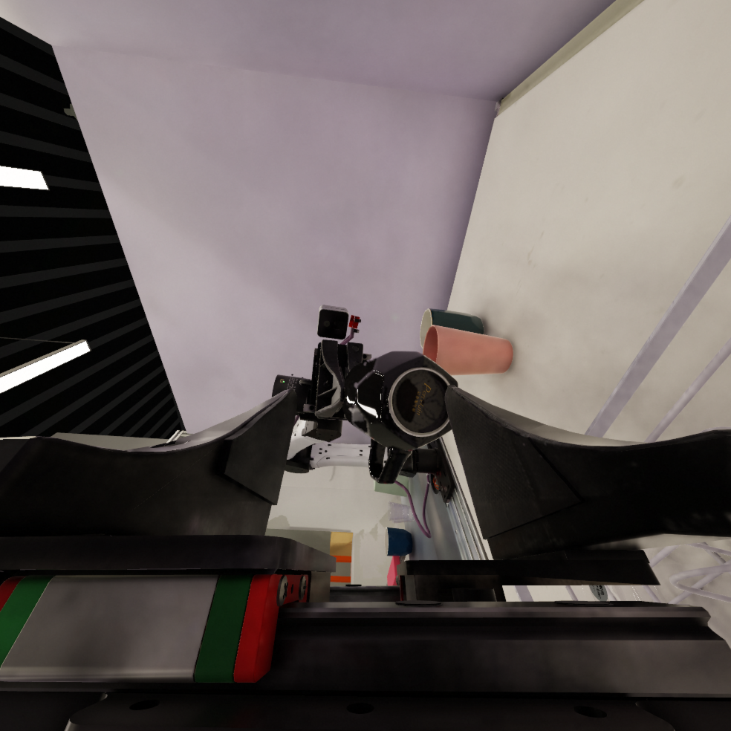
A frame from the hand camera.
Which sits closer to the camera, the black cup at (391,395) or the blue mug at (394,544), in this frame? the black cup
Say whether the pink cup at (449,356) is located less than 76 centimetres from the camera that shot this. Answer yes or no. yes
Along the viewing direction, how far away is the surface at (461,155)? (Unit: cm) No need to be exact. Write numbers in words. sixty-three centimetres
How far is the black cup at (391,395) to the pink cup at (449,356)? (Unit: cm) No need to be exact. Write numbers in words. twenty-seven centimetres
